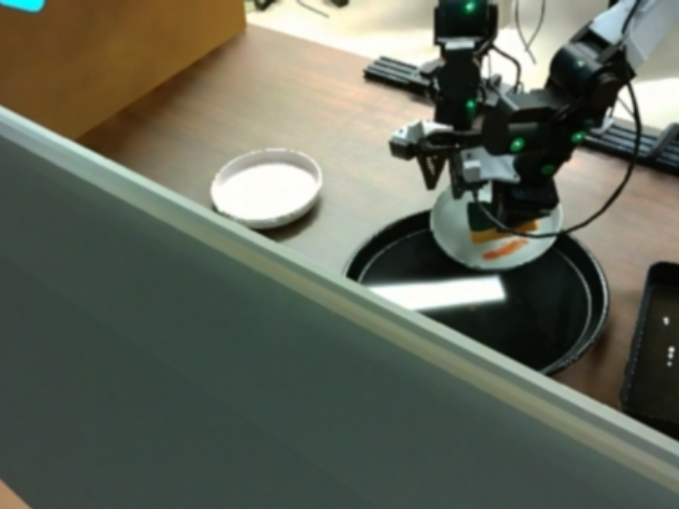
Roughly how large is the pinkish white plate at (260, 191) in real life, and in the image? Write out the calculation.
Actual span ≈ 18.1 cm
Edges: (212, 185), (319, 185)
Span in pixels = 319 - 212 = 107 px
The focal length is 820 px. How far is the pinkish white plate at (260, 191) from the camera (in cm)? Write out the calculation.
Distance = focal length * actual span / span in pixels = 820 * 18.1 / 107 = 138.7 cm
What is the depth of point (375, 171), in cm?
138.7
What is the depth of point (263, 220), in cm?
130.1
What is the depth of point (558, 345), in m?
1.067
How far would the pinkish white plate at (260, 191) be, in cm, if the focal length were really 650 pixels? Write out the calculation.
Distance = focal length * actual span / span in pixels = 650 * 18.1 / 107 = 110.0 cm
